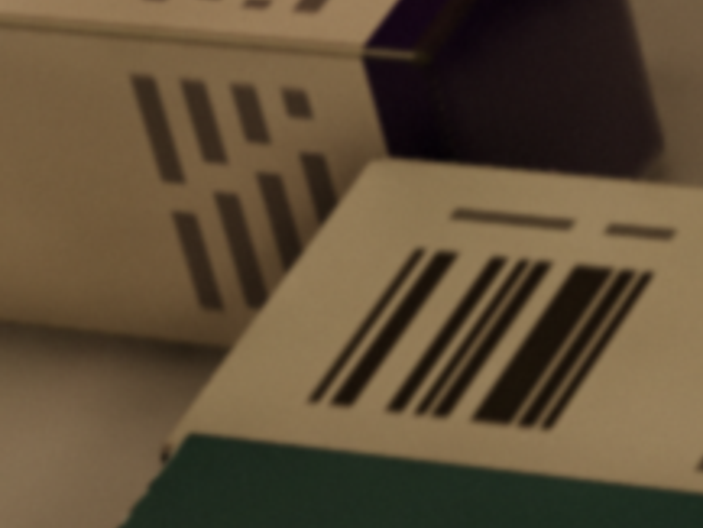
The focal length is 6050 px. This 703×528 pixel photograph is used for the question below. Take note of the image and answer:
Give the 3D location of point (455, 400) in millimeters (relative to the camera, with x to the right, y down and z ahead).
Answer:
(8, 11, 469)

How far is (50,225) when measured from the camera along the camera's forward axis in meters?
0.527

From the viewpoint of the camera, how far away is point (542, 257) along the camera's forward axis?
18.96 inches

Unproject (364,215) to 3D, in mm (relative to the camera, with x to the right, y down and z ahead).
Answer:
(1, -4, 492)

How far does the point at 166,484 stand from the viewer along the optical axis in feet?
1.514

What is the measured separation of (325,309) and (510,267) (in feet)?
0.050

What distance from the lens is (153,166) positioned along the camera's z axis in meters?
0.517

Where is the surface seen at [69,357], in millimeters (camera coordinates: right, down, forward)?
(-25, 8, 533)

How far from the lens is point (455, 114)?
19.68 inches

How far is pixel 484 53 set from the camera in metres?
0.503

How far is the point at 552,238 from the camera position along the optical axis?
19.04 inches

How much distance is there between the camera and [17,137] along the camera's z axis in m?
0.522

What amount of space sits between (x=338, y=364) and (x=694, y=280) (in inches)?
1.14

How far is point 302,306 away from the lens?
48.4 centimetres

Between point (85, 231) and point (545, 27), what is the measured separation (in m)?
0.045
